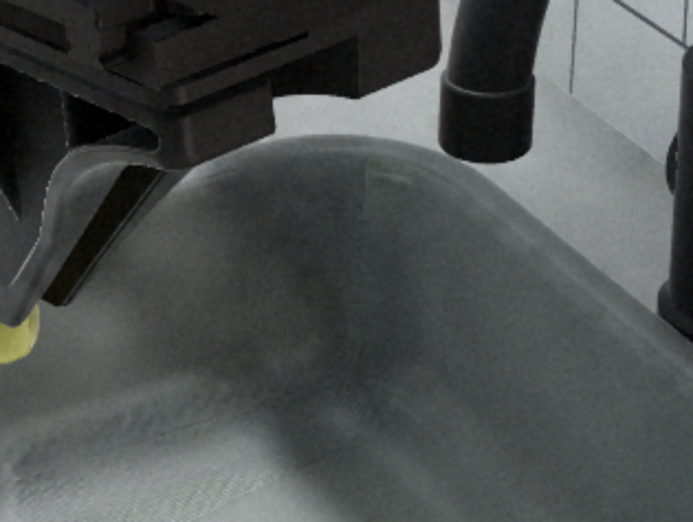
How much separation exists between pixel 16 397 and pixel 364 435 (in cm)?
9.1

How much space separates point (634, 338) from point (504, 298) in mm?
53

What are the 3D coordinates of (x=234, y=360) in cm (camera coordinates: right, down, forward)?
(-2.9, 2.5, 75.3)

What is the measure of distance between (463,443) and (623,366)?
0.075m

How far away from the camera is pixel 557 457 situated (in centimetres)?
70.1

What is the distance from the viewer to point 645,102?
749 millimetres

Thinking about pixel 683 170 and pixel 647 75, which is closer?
pixel 683 170

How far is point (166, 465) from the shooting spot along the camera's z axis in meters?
0.740

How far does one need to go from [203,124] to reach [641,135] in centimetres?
31.3

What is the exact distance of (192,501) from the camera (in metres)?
0.731

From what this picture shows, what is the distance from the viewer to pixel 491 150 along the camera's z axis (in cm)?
57.2

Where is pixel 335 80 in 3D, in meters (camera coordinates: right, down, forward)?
(-0.002, -0.029, 0.482)

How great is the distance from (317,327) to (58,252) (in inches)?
9.17

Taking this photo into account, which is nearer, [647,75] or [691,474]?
[691,474]

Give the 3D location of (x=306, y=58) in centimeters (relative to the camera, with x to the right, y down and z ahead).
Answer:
(-0.7, -3.3, 48.6)

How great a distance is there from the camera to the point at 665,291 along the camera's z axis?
0.684 m

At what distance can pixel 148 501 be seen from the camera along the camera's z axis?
0.731 m

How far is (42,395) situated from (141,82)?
285mm

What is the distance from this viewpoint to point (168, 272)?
0.734m

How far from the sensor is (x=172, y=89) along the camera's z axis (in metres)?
0.451
